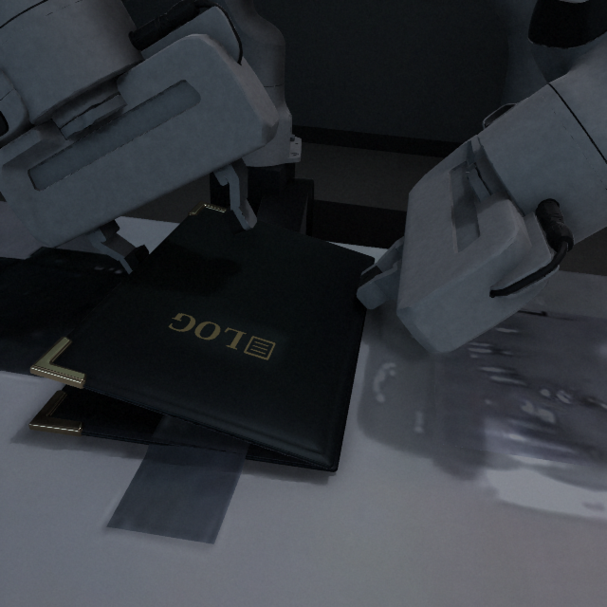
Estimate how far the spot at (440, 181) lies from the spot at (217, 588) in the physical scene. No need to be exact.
~12 inches
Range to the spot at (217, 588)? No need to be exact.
~9 inches
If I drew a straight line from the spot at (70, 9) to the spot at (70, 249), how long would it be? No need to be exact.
~8 inches
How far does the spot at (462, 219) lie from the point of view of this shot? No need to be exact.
~13 inches
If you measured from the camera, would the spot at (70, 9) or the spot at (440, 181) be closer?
the spot at (70, 9)
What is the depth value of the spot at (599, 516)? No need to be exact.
~10 inches
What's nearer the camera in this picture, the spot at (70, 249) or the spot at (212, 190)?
the spot at (70, 249)
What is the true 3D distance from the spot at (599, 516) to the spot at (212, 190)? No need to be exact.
~36 inches
